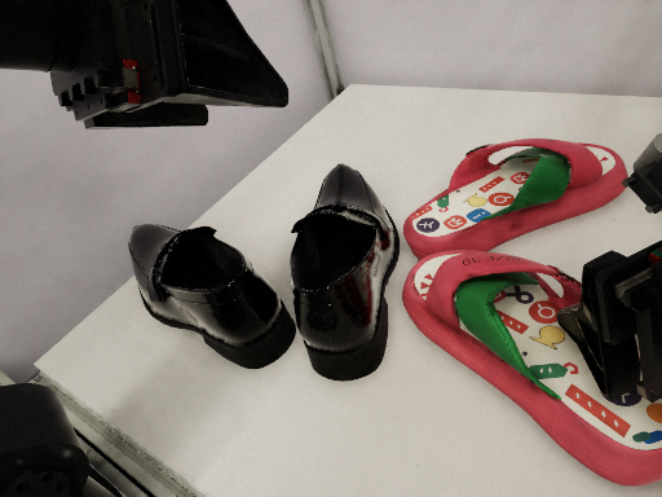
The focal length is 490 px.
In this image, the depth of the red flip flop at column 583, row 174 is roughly 0.500 metres.
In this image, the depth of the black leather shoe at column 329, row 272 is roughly 0.535 metres.
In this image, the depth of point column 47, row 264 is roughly 0.613 metres.
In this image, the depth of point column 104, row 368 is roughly 0.535 metres.
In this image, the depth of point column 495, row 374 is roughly 0.392 metres.
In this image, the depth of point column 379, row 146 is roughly 0.743 metres.
